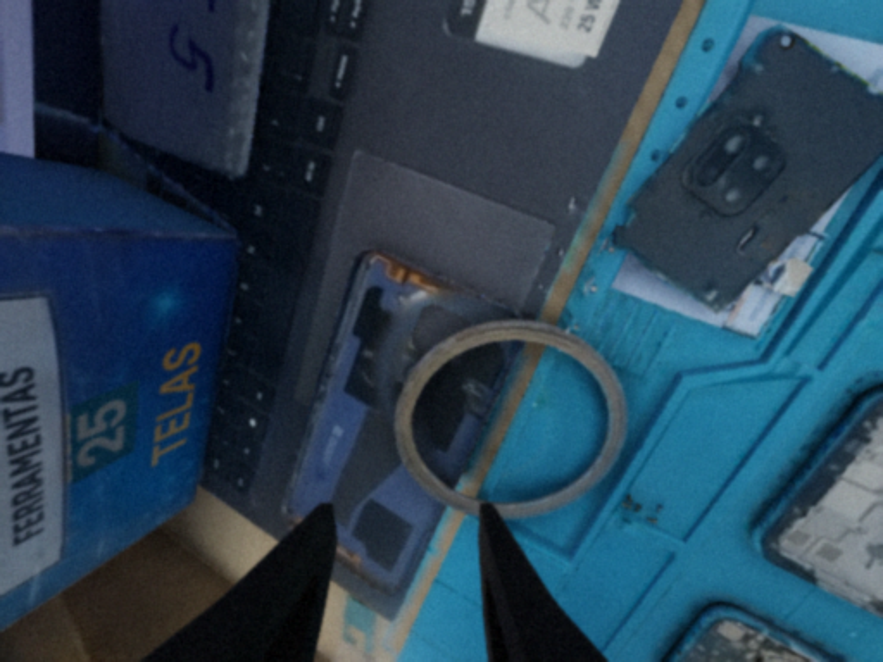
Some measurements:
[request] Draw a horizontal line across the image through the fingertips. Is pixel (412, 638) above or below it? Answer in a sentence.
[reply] In the image, pixel (412, 638) is below the fingertips.
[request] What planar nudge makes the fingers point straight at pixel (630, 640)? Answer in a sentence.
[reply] The sideways and vertical offset from the gripper's axis to pixel (630, 640) is 93 millimetres to the right and 108 millimetres down.
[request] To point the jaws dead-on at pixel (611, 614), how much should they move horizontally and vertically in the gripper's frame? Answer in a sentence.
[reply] Pointing the fingers straight at pixel (611, 614) calls for a shift of 85 millimetres to the right and 98 millimetres down.
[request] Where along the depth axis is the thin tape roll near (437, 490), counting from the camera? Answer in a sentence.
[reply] The thin tape roll near (437, 490) is at a depth of 151 millimetres.
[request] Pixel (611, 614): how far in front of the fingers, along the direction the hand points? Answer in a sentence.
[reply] Counting only the direction the gripper points, pixel (611, 614) is ahead of the jaw tips by 35 millimetres.
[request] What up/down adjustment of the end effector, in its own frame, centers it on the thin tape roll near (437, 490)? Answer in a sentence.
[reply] The up/down move of the end effector in its own frame that lines it up with the thin tape roll near (437, 490) is 38 millimetres down.
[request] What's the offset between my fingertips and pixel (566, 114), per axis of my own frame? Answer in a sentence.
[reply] Using the gripper's own axes, the move from the fingertips to pixel (566, 114) is 50 millimetres to the right, 102 millimetres up and 67 millimetres forward.
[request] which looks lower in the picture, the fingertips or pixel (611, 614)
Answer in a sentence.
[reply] Pixel (611, 614) is lower in the picture.
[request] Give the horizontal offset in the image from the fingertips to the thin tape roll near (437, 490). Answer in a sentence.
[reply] The left/right displacement of the thin tape roll near (437, 490) relative to the tool tip is 7 millimetres to the right.
